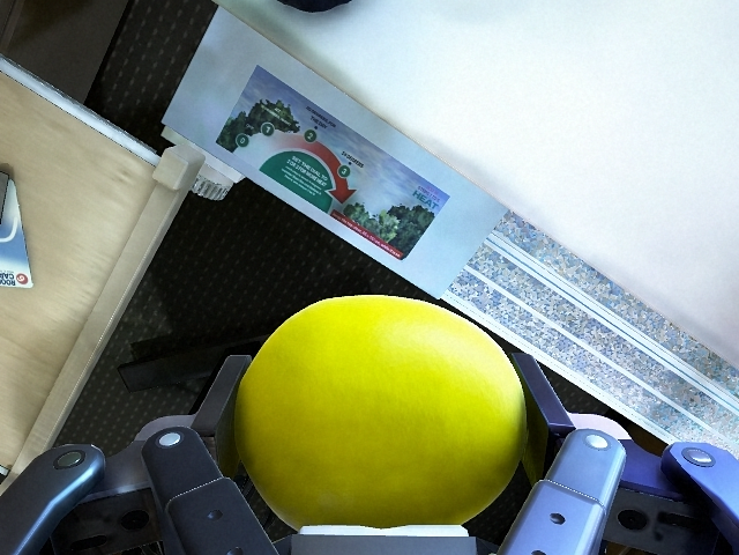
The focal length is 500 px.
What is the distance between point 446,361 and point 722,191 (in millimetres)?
267

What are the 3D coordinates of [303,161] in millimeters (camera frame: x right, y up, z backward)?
(-59, 104, -449)

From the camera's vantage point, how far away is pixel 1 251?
1.271 feet

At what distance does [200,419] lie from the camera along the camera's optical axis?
0.118m

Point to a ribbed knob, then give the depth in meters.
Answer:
[210,187], 0.477 meters

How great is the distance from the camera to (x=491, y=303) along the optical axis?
0.499 meters

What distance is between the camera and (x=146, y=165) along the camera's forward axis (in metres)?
0.365

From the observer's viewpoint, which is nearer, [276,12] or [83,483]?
[83,483]

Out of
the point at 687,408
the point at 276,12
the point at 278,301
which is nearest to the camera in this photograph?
the point at 276,12

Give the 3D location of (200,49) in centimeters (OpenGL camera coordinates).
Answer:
(-14.1, 19.0, -41.8)

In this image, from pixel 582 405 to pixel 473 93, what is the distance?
1.163 meters

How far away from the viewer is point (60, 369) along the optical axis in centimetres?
42.6

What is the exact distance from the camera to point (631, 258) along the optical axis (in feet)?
1.009

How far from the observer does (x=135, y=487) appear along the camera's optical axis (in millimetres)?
102

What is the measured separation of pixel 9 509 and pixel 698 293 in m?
0.354

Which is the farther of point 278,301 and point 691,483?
point 278,301

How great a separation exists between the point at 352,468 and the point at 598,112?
25.2 centimetres

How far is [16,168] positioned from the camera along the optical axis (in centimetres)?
36.7
